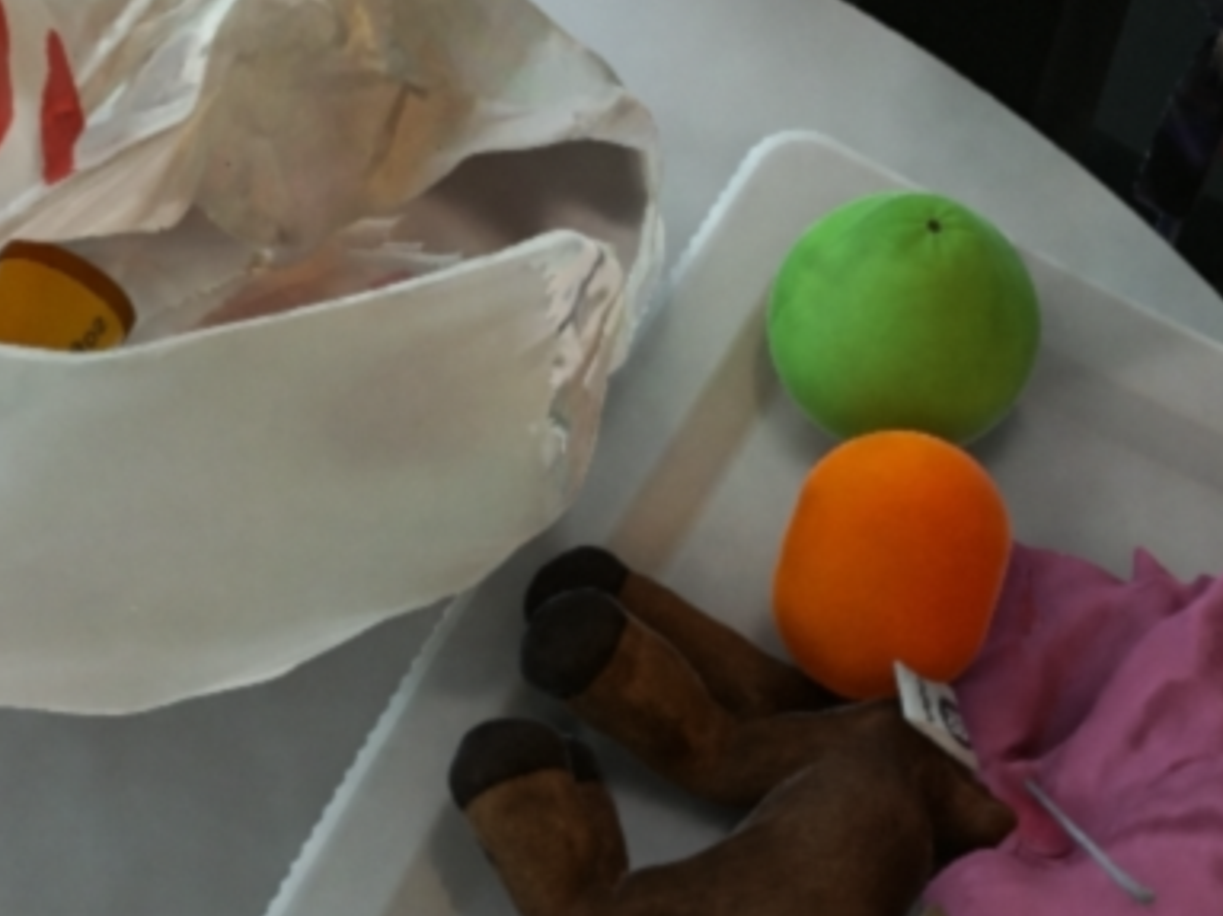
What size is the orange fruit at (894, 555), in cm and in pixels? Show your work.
Real size ≈ 7.4 cm
Edge pixels: (848, 695), (934, 437)
Apparent size = √((934 - 848)² + (695 - 437)²) = 272 px
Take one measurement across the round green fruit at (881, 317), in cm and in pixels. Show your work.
Real size ≈ 7.8 cm
Edge pixels: (766, 314), (1040, 322)
Apparent size = √((1040 - 766)² + (322 - 314)²) = 274 px
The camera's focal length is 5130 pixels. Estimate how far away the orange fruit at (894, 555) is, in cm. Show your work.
Distance from the camera = focal length · real size / apparent size = 5130 · 7.4 / 272 = 139.6 cm
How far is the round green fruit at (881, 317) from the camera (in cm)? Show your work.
Distance from the camera = focal length · real size / apparent size = 5130 · 7.8 / 274 = 146.0 cm
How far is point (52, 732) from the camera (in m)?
1.584
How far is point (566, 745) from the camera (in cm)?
137.3
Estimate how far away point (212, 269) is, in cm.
164.5
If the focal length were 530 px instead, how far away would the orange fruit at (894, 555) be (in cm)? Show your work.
Distance from the camera = focal length · real size / apparent size = 530 · 7.4 / 272 = 14.4 cm
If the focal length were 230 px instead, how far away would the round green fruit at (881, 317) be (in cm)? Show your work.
Distance from the camera = focal length · real size / apparent size = 230 · 7.8 / 274 = 6.5 cm
